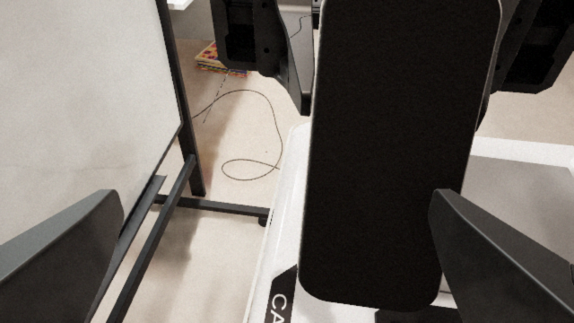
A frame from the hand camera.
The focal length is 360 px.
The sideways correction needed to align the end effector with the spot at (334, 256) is two centimetres to the right.
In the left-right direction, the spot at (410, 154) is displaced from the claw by five centimetres to the right.
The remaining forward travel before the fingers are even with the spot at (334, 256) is two centimetres.
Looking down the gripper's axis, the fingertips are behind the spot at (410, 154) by three centimetres.
